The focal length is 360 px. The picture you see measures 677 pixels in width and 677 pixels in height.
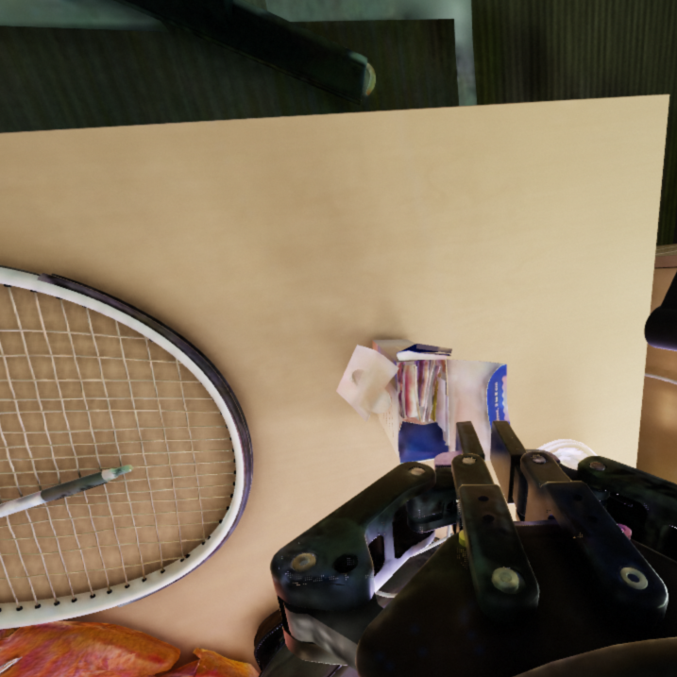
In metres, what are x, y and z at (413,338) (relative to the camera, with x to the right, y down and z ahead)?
(0.077, 0.008, 0.326)

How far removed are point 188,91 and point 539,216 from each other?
3.074 feet

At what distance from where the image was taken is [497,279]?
323mm

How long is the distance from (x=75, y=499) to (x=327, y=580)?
338mm

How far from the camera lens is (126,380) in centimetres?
30.9

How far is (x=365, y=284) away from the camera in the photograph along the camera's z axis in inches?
12.63

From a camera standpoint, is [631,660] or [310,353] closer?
[631,660]

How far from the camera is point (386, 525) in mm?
92

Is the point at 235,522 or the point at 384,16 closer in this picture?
the point at 235,522

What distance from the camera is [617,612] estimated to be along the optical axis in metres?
0.046

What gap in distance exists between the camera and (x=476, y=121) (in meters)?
0.313

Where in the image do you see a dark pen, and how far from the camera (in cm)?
(100,481), 30.6 cm

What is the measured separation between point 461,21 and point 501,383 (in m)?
1.157

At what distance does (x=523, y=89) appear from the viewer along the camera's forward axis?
1.053 meters

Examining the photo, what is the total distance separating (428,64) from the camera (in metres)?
1.045

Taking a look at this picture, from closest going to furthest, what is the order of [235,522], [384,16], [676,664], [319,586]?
[676,664] → [319,586] → [235,522] → [384,16]

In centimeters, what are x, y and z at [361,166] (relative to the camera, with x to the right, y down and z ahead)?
(3.1, -11.8, 31.4)

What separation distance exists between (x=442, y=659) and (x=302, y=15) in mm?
1220
